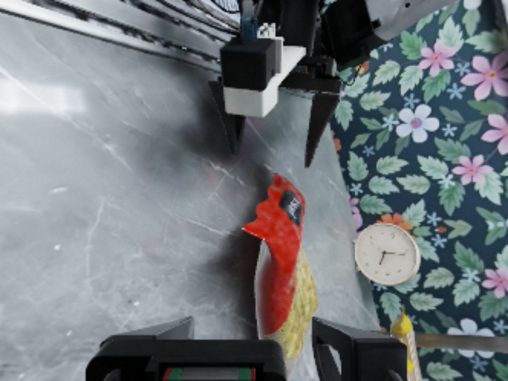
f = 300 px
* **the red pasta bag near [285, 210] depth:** 28.8 centimetres.
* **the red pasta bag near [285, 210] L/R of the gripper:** Right.
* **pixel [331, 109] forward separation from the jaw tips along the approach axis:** 6.6 centimetres.
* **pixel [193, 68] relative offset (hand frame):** Left: 6.4 centimetres / up: 20.7 centimetres / forward: 12.8 centimetres.
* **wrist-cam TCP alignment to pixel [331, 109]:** Right: 6.7 centimetres / up: 15.1 centimetres.
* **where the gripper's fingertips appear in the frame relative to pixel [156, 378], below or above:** Above.
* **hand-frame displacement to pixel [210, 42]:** Left: 5.1 centimetres / up: 24.9 centimetres / forward: 16.2 centimetres.
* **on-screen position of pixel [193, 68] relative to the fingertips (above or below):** Above.
